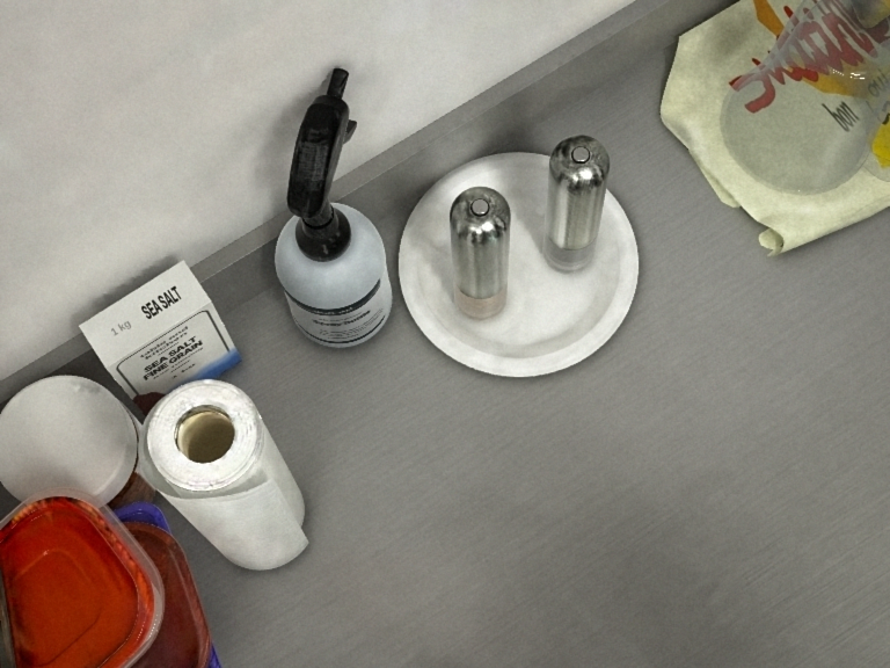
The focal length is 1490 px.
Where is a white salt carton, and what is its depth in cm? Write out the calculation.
Location: (157, 343)
Edge pixels: (110, 374), (215, 308)
Apparent size = sqrt((215 - 110)^2 + (374 - 308)^2) = 124 px
Physical size: about 10.2 cm
Distance from the camera = focal length * physical size / apparent size = 1490 * 10.2 / 124 = 122.6 cm
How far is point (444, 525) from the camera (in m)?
1.336
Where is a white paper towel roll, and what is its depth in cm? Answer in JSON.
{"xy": [249, 489], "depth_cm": 107.2}
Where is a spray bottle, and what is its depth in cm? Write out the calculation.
Location: (354, 266)
Edge pixels: (285, 294), (385, 259)
Apparent size = sqrt((385 - 285)^2 + (294 - 259)^2) = 106 px
Physical size: about 9.2 cm
Distance from the camera = focal length * physical size / apparent size = 1490 * 9.2 / 106 = 129.3 cm
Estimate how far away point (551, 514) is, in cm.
133.7
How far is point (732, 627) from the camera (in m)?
1.302
